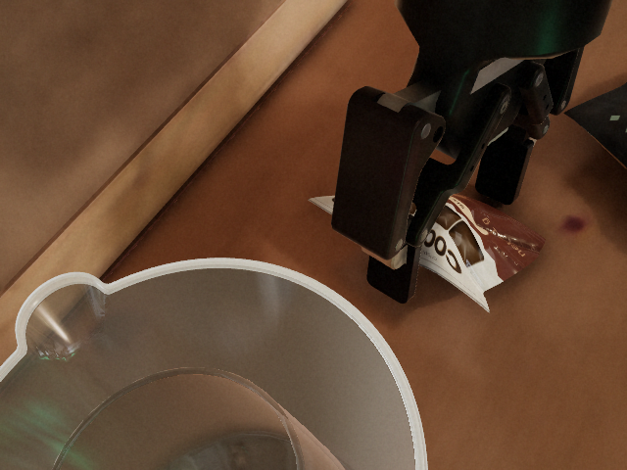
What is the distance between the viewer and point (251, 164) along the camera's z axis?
1.316 feet

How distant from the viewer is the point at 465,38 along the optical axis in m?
0.225

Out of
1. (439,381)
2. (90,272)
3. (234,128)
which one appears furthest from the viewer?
(234,128)

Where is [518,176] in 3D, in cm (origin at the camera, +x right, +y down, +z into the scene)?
(10.2, -2.9, 33.7)

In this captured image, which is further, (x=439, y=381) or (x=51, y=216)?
(x=51, y=216)

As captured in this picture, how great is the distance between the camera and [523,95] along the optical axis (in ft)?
0.912

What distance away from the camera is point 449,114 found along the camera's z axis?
0.241m

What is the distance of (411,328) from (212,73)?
184 mm

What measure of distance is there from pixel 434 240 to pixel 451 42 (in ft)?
0.315

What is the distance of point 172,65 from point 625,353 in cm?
26.3

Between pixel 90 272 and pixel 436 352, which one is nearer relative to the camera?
pixel 436 352

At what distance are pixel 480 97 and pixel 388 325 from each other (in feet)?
0.398

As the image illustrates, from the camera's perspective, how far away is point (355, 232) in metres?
0.251

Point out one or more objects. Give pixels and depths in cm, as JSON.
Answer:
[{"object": "snack packet", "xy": [506, 248], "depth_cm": 32.2}]

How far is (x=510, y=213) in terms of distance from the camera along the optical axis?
0.351m

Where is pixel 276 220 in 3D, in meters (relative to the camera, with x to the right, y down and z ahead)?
(-0.020, -0.008, 0.372)

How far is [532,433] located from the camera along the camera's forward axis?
0.927ft

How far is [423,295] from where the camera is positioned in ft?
1.083
